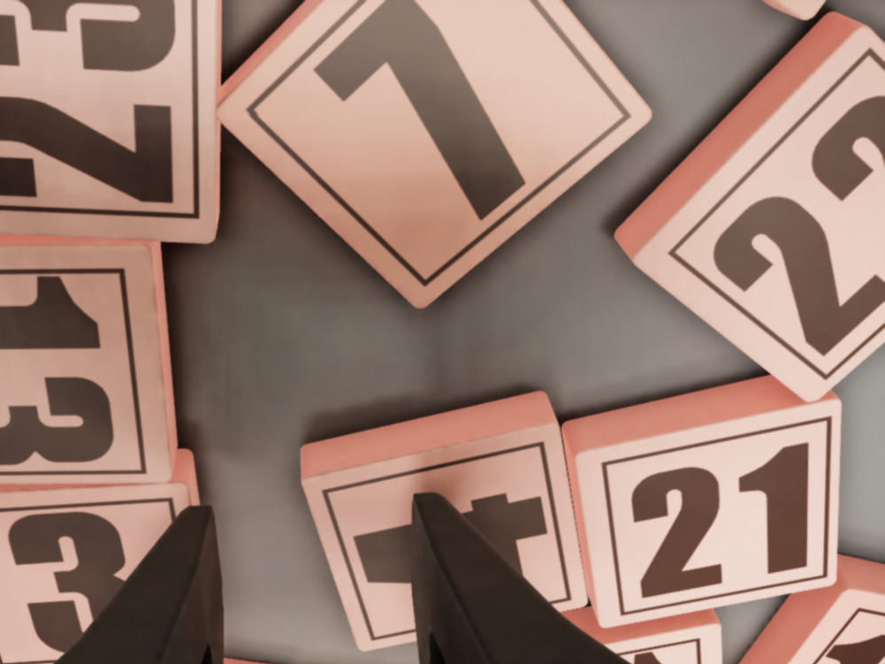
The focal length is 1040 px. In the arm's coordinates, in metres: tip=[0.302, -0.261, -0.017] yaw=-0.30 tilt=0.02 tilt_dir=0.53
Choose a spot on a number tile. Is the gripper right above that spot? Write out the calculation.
Number tile: at (497, 128)
Going straight down, the gripper lands at: (312, 502)
Error right in the picture: about 0.020 m
Error up in the picture: about 0.044 m
Picture right, in the arm's axes = (cos(yaw), sin(yaw)) = (cos(-0.30), sin(-0.30)) = (0.955, -0.296)
Picture up, in the arm's axes = (-sin(yaw), cos(yaw)) = (0.296, 0.955)
Move = error right * picture right + error up * picture up = 0.020 * (0.955, -0.296) + 0.044 * (0.296, 0.955) = (0.032, 0.036) m
Target = tip + move = (0.302, -0.261) + (0.032, 0.036) = (0.334, -0.225) m
Length of the move = sqrt(0.032^2 + 0.036^2) = 0.048 m
Lined up (within 0.02 m)? 0.048 >= 0.02, so no
